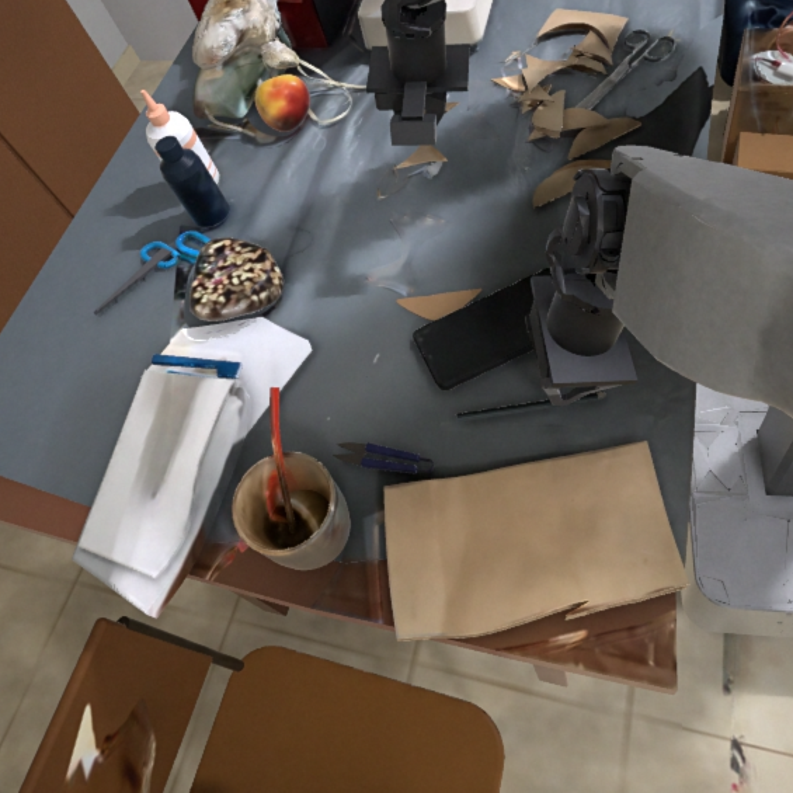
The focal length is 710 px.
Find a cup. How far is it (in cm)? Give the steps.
Location: (257, 528)
Edges: (249, 469), (336, 556)
Apparent span = sqrt((336 - 249)^2 + (556 - 469)^2) = 123 px
Actual span ≈ 10.5 cm
Distance = focal length * actual span / apparent span = 710 * 10.5 / 123 = 60.6 cm
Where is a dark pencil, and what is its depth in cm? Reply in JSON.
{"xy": [503, 410], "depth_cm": 67.7}
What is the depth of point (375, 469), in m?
0.68
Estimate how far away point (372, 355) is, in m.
0.75
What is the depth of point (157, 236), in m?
0.91
